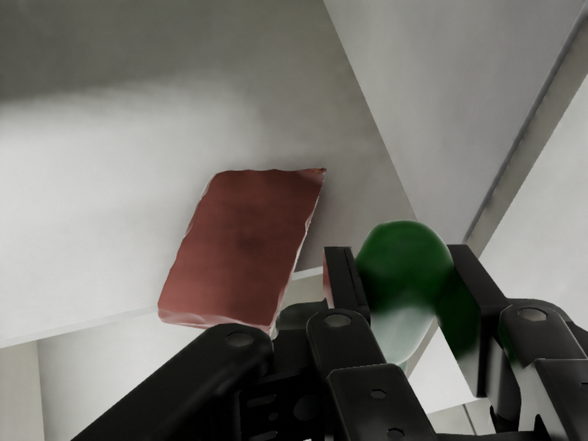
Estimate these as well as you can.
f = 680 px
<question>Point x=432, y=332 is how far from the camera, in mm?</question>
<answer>519 mm.</answer>
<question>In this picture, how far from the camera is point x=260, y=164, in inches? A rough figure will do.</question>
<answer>That's 20 in.</answer>
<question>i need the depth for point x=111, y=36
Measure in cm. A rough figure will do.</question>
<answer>58 cm.</answer>
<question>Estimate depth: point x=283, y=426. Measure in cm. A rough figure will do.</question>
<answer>Somewhere near 12 cm.</answer>
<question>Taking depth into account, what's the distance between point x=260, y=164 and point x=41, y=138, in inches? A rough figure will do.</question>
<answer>I'd say 7 in.</answer>
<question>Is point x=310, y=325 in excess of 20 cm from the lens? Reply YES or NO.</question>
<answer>NO.</answer>
